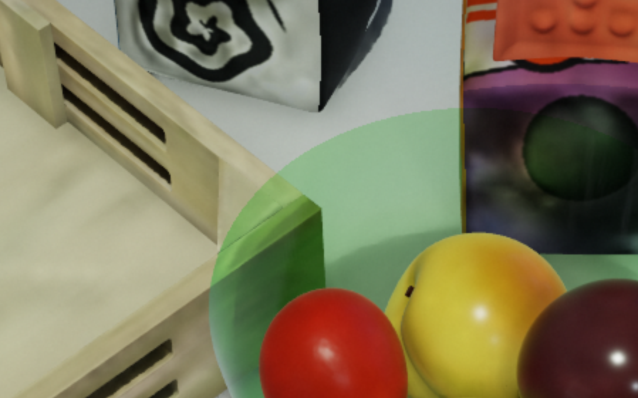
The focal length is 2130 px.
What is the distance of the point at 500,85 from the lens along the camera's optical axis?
2.170ft

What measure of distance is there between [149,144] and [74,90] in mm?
42

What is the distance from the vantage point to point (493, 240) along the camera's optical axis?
25.03 inches

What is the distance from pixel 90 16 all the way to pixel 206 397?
7.57 inches

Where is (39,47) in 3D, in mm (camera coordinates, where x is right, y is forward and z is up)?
(-96, 729, 52)

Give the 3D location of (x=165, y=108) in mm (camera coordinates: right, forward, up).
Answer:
(-50, 694, 29)

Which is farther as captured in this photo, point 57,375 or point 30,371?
point 30,371

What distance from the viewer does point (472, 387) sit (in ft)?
2.03

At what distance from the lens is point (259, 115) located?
76.6 centimetres

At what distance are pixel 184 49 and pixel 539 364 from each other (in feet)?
0.74

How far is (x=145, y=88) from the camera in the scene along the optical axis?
70.0 centimetres

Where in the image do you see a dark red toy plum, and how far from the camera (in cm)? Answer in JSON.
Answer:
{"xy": [611, 397], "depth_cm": 57.8}

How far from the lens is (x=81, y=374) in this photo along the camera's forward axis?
62.0 centimetres

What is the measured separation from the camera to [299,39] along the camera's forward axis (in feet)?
2.42

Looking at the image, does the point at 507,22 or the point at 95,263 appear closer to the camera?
the point at 507,22

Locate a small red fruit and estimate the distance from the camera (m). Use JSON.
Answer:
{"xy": [310, 353], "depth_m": 0.601}

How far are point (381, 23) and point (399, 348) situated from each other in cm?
21.0

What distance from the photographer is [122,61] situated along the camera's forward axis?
70.9 centimetres
